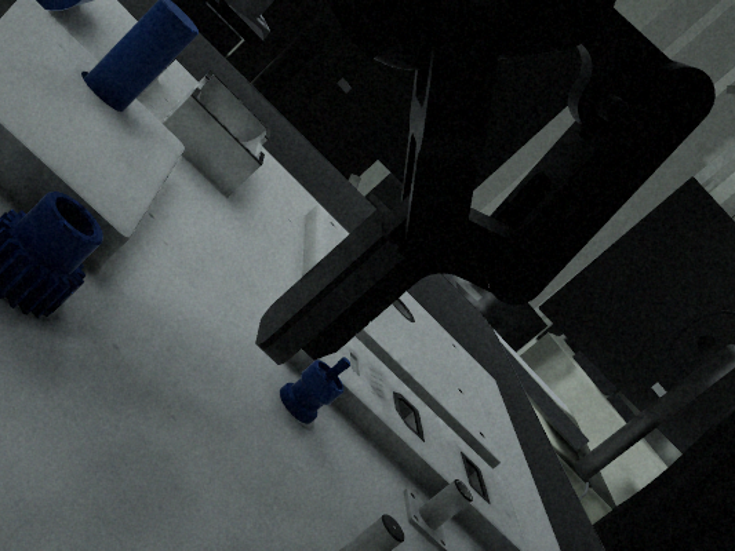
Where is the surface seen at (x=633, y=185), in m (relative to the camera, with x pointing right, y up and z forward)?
(0.053, 0.018, 0.188)

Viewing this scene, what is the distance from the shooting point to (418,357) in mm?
404

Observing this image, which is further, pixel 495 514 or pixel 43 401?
pixel 495 514

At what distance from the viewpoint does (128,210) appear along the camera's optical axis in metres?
0.245

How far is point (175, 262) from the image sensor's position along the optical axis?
28.5 cm

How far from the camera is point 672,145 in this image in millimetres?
186

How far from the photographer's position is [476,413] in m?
0.415

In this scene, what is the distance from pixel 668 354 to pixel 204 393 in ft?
5.231

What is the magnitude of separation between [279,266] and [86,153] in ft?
0.424

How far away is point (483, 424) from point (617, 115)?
0.247 m

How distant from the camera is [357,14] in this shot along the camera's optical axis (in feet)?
0.582

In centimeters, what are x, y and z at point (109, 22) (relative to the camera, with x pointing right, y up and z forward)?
(-11.8, 11.6, 42.6)

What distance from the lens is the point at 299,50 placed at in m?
1.246

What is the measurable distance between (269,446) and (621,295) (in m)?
1.526

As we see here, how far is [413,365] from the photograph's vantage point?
38.6 cm

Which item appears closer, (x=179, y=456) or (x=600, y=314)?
(x=179, y=456)

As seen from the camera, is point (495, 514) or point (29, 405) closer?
point (29, 405)
